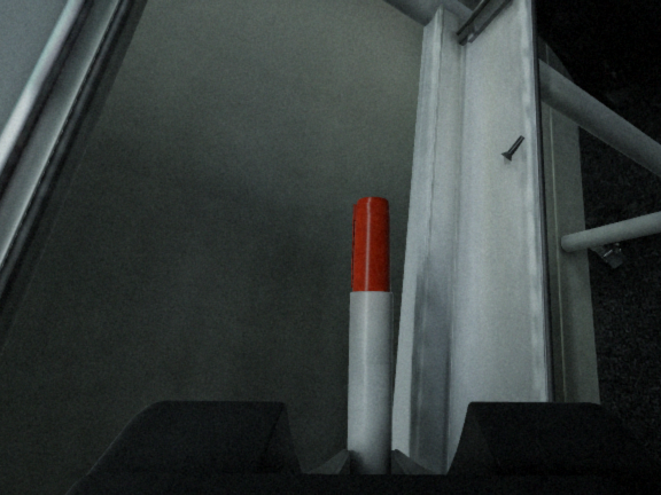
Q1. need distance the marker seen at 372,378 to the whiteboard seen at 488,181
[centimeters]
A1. The direct distance between the marker seen at 372,378 and the whiteboard seen at 488,181 works out to 15.4 centimeters.

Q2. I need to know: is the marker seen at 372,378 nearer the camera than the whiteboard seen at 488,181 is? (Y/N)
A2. Y

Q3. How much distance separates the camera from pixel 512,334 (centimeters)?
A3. From the viewpoint of this photo, pixel 512,334 is 18.0 centimeters away.

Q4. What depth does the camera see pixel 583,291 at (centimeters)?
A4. Pixel 583,291 appears at a camera distance of 75.0 centimeters.

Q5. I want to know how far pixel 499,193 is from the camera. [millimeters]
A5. Pixel 499,193 has a depth from the camera of 213 millimeters.

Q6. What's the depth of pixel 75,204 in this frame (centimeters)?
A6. Pixel 75,204 is at a depth of 43.3 centimeters.

